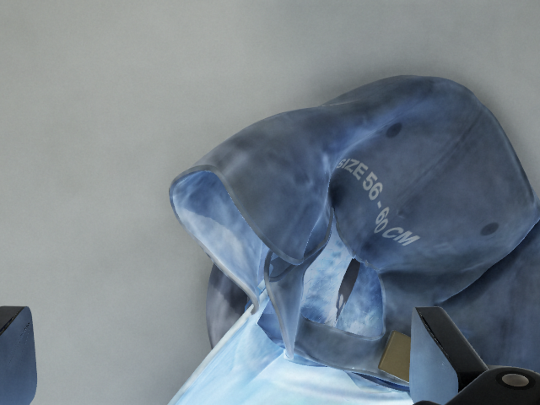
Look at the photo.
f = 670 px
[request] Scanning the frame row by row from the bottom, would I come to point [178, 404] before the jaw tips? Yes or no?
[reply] Yes
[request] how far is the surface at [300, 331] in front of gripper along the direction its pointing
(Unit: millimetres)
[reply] 120 mm
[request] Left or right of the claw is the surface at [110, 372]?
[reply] Left
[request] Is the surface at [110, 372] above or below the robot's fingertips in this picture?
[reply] Below
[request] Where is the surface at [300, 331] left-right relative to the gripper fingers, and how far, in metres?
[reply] 0.026 m to the right
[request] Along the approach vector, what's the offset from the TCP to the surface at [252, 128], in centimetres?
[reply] 6.9 cm
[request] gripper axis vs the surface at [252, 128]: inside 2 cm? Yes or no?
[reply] No
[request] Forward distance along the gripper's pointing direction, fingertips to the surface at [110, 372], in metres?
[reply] 0.144 m
